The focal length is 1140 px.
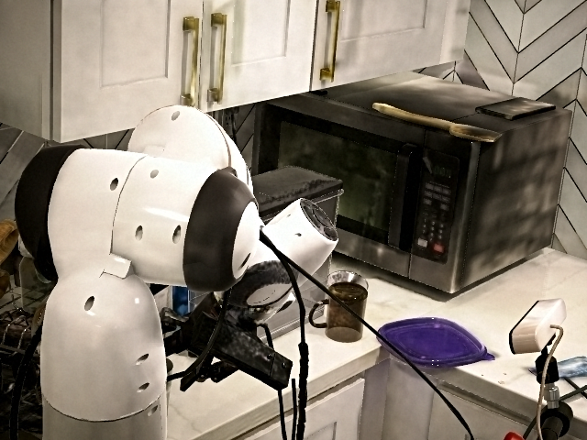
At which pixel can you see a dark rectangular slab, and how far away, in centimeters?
(511,106), 232.9 centimeters

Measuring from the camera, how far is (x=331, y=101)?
2.294 m

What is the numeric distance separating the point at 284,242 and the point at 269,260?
3.7 cm

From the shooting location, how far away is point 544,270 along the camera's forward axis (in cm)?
241.0

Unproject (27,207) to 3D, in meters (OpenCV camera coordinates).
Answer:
(-0.230, -0.011, 0.987)

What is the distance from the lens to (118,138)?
7.453 ft

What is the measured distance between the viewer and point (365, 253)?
7.553ft

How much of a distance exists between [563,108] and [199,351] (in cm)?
116.2

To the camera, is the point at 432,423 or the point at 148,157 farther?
the point at 432,423

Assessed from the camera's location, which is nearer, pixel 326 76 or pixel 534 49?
pixel 326 76

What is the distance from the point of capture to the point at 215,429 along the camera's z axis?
5.599 ft

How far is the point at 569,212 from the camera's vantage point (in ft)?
8.173

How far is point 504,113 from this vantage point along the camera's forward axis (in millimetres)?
2274

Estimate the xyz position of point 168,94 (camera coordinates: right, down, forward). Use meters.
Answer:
(-0.206, -0.206, 1.880)

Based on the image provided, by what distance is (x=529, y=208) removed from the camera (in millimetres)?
2352

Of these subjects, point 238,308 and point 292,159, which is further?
point 292,159

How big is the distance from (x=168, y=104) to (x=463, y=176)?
579 mm

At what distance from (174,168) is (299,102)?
1359mm
